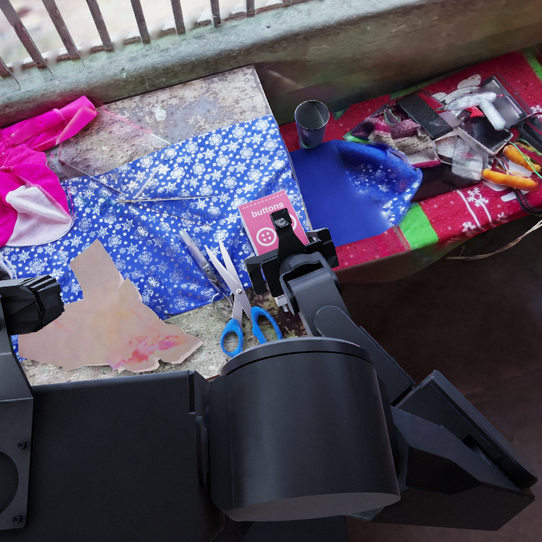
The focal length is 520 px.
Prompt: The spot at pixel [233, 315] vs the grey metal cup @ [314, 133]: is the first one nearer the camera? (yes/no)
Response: Yes

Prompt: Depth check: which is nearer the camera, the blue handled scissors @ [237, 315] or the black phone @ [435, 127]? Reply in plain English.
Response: The blue handled scissors is nearer.

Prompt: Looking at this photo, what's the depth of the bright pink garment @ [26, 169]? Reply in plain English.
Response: Approximately 39 inches.

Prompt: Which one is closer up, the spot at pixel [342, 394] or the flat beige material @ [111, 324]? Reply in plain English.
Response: The spot at pixel [342, 394] is nearer.

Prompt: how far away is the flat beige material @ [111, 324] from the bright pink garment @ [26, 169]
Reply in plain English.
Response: 14 inches

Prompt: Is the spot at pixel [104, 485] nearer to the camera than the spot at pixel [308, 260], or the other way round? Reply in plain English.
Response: The closer one is the spot at pixel [104, 485].

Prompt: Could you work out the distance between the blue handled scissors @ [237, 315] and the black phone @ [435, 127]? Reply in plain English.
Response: Around 27 inches, point to point.

